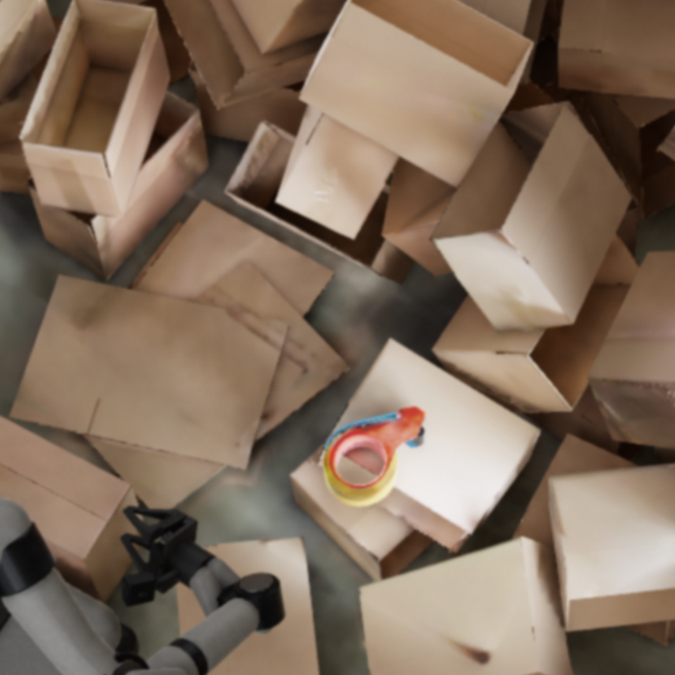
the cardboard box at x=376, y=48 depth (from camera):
3.71 m
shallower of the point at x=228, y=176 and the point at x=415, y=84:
The point at x=415, y=84
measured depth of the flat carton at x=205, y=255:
4.24 m
